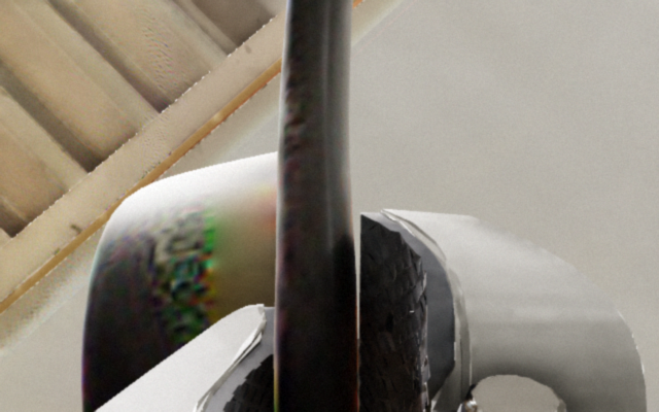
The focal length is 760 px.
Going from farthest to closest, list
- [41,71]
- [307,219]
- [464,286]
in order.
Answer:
[41,71], [307,219], [464,286]

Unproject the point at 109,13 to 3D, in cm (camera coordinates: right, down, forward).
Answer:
(-14.1, -12.3, 48.8)

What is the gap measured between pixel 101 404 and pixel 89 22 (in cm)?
40.5

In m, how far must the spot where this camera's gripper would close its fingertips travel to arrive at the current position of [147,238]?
0.049

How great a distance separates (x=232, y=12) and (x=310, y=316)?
1.478ft

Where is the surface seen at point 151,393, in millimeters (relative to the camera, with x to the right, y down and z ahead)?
(-20, 21, 85)

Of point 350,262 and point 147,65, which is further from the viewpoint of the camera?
point 147,65

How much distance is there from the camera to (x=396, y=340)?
0.280ft

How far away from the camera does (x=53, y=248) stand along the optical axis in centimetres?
42.8

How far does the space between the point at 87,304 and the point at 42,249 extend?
0.304m

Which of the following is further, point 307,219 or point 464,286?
point 307,219

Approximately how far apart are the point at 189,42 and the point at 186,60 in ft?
0.037

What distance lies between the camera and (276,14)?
506mm

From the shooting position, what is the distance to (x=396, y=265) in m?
0.082

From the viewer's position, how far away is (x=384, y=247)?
0.278 feet

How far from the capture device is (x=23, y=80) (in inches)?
18.41

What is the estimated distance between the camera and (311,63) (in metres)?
0.108

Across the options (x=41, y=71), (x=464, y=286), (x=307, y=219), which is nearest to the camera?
(x=464, y=286)

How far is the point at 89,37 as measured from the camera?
0.486 m

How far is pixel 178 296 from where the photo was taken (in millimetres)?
138

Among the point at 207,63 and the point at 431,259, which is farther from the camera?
the point at 207,63

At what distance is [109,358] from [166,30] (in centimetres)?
38.2

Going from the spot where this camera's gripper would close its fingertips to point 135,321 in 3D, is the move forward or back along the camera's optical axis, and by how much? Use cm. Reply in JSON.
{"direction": "forward", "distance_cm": 2.0}

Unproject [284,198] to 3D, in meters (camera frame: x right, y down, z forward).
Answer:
(-0.006, -0.001, 0.097)

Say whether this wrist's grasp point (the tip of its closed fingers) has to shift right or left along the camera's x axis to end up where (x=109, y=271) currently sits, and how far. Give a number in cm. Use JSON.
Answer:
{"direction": "left", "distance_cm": 4.1}

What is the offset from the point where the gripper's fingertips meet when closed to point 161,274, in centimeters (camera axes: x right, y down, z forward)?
(-3.0, -0.7, 2.5)

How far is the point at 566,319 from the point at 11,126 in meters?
0.429
